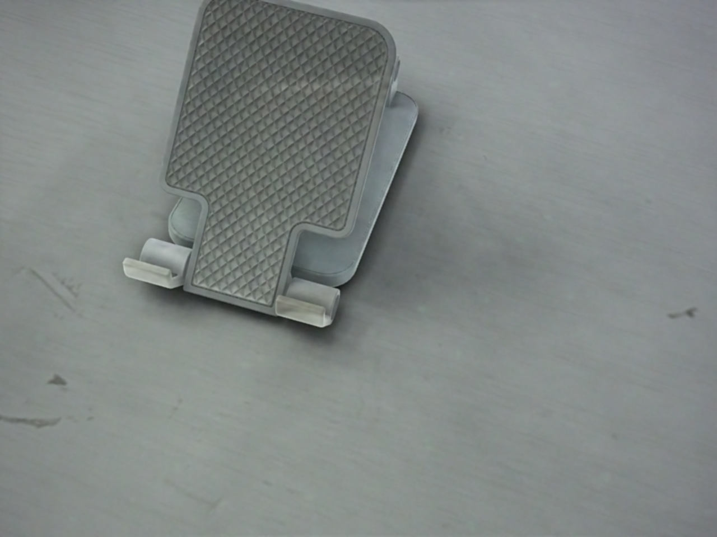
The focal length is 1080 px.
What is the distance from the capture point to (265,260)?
342 millimetres

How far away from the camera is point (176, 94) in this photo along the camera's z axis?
0.430 m

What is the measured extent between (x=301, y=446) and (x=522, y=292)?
0.101 metres

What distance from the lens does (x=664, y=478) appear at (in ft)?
1.050

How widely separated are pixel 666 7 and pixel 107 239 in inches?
11.79

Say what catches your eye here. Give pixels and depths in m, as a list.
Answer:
- phone stand (280, 175): 0.339 m

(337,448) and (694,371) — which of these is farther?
(694,371)

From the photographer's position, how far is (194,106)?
341 mm

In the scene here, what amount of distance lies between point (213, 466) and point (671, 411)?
14.3cm

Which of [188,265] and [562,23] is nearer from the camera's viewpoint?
[188,265]

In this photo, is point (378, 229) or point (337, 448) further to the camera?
point (378, 229)

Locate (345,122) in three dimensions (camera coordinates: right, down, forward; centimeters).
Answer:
(-0.4, -4.5, 33.5)

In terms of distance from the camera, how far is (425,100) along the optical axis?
0.444m

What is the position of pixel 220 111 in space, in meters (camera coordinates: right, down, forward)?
(-0.043, -0.049, 0.341)

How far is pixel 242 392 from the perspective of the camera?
32.7 cm

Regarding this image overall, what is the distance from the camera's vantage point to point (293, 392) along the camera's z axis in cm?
32.9

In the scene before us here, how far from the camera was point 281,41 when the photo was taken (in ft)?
1.102
